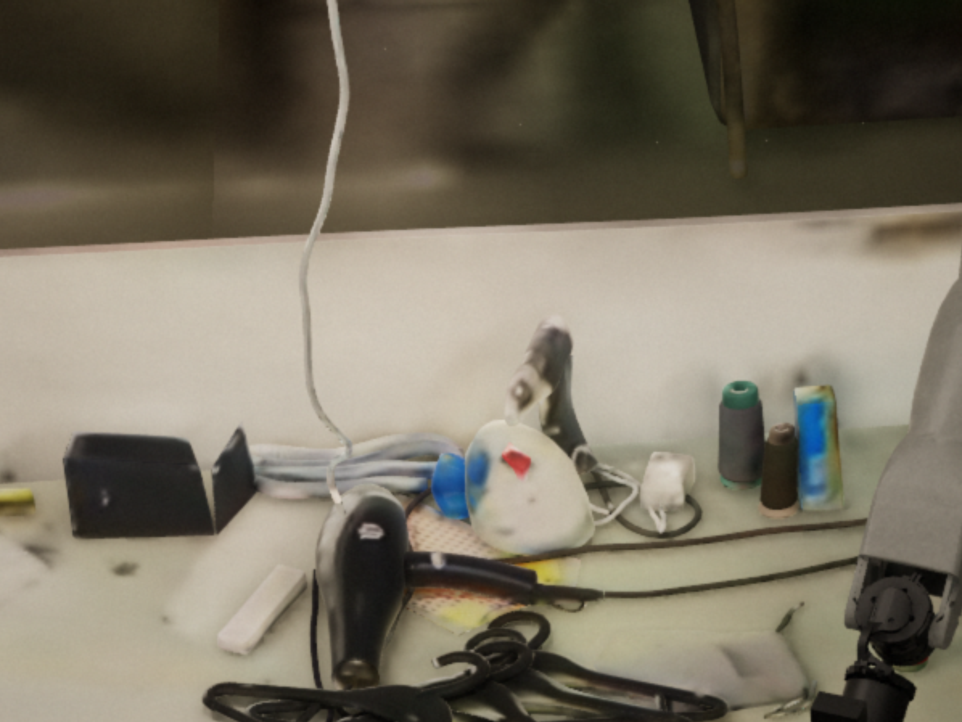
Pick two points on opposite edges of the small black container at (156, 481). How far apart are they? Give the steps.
Actual size ≈ 20.5 cm
Opposite edges: (66, 487), (255, 476)
Size in pixels = sqrt((255 - 66)^2 + (487 - 476)^2) = 189 px
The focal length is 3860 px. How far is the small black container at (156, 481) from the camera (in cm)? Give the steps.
Distance = focal length * actual size / size in pixels = 3860 * 20.5 / 189 = 418.7 cm
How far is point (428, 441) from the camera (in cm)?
415.7
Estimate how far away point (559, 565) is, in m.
4.003
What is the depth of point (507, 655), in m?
3.853
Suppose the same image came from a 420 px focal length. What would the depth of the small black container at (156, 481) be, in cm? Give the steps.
Distance = focal length * actual size / size in pixels = 420 * 20.5 / 189 = 45.6 cm
